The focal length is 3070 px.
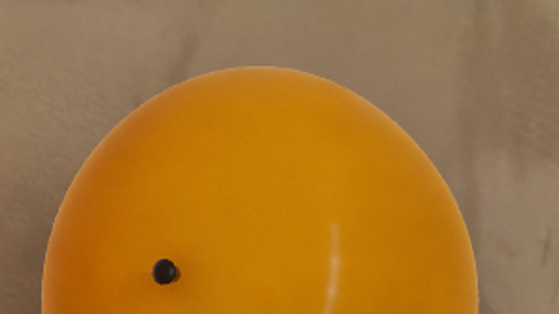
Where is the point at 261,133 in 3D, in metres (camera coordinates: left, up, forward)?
(0.003, 0.004, 0.510)

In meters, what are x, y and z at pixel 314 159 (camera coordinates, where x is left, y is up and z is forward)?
(-0.006, 0.000, 0.508)

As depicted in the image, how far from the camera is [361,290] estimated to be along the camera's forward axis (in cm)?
50.2

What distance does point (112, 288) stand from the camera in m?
0.508

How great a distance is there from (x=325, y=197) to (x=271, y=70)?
0.034 metres

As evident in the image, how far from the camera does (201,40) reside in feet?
2.015

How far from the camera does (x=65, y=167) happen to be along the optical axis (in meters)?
0.595

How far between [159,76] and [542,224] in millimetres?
81

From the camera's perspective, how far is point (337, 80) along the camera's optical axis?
61.1 cm

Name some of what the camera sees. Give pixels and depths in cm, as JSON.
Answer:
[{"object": "yellow-orange round fruit", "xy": [280, 275], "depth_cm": 49.9}]

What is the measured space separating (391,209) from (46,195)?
0.103m

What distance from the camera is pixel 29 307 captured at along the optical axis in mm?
576

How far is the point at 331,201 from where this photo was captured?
0.504 meters

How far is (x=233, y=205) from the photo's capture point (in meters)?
0.503
